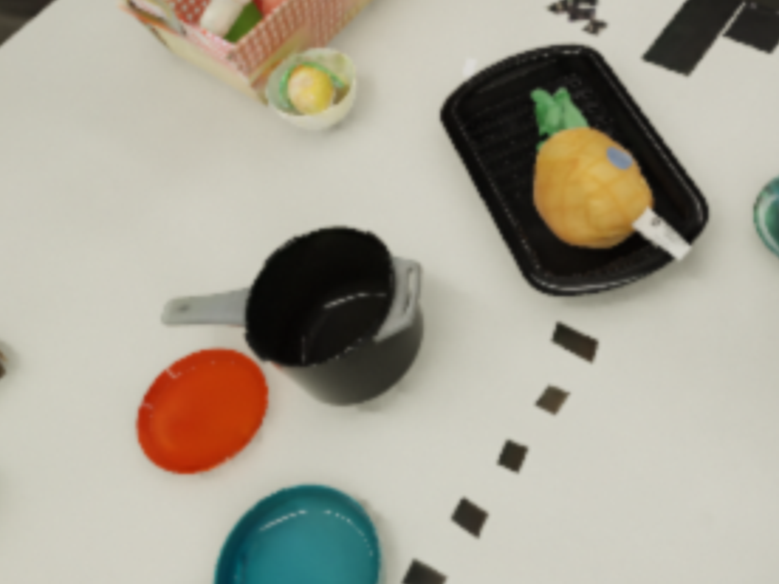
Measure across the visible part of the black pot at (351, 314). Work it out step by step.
Actual span ≈ 11.1 cm
Edges: (273, 365), (343, 225)
Span in pixels = √((343 - 273)² + (365 - 225)²) = 157 px
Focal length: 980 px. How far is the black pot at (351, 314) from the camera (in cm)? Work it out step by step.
Depth = focal length · actual span / span in pixels = 980 · 11.1 / 157 = 69.3 cm
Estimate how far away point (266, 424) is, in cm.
73.1
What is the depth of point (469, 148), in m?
0.819
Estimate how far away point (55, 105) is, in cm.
96.5
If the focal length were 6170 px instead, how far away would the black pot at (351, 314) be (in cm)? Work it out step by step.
Depth = focal length · actual span / span in pixels = 6170 · 11.1 / 157 = 436.2 cm
